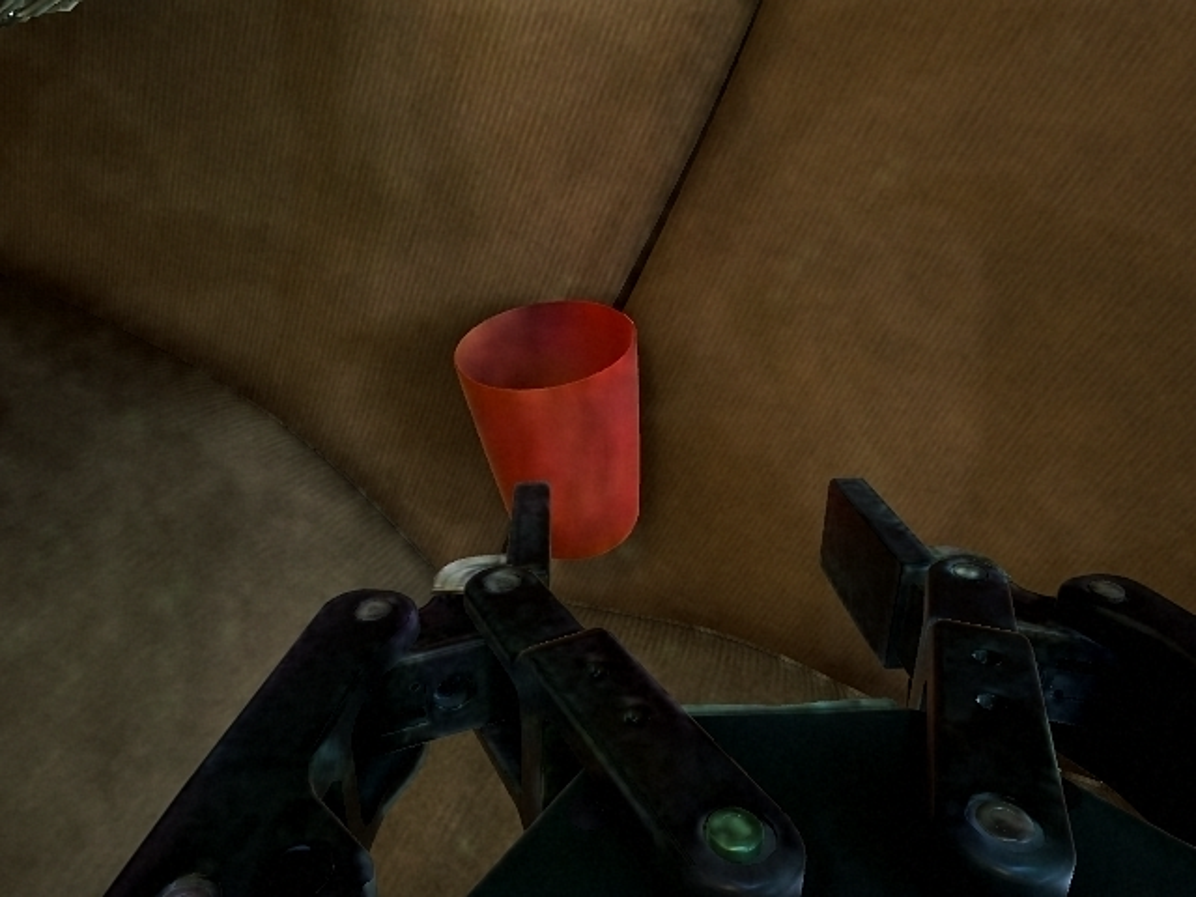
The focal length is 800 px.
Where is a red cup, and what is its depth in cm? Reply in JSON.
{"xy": [535, 400], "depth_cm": 29.3}
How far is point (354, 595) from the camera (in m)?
0.12
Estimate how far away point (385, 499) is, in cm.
40.8
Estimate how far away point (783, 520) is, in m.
0.36
